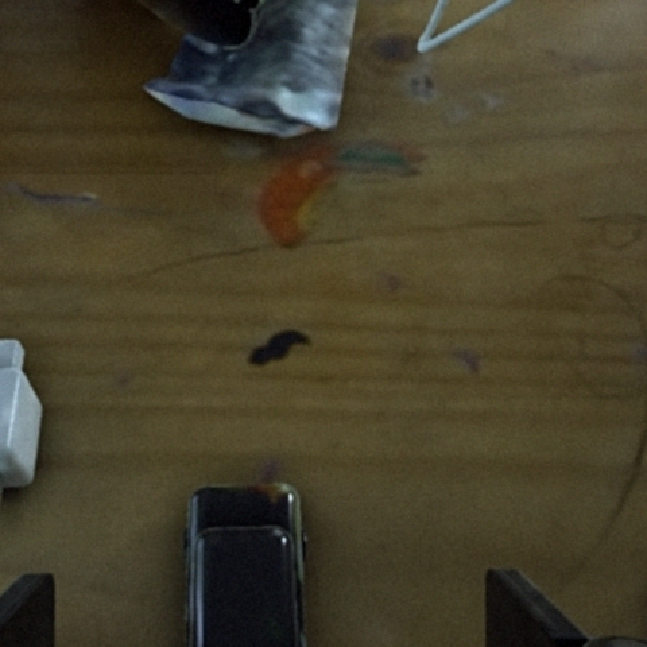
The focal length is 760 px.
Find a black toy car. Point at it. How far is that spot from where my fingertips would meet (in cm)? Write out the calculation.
Where the fingertips would meet: pixel (269, 605), depth ≈ 15.5 cm
Black toy car: pixel (259, 569), depth ≈ 19.0 cm
Forward = object depth - fingertip depth = 19.0 - 15.5 = 3.5 cm
Right of the fingertips ≈ -0.3 cm
Down from the fingertips ≈ 0.4 cm
Straight-line distance = sqrt(forward^2 + right^2 + down^2) = sqrt(3.5^2 + (-0.3)^2 + 0.4^2) = 3.5 cm
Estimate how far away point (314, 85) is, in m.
0.286
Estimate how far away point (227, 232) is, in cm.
28.0
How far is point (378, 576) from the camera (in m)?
0.213
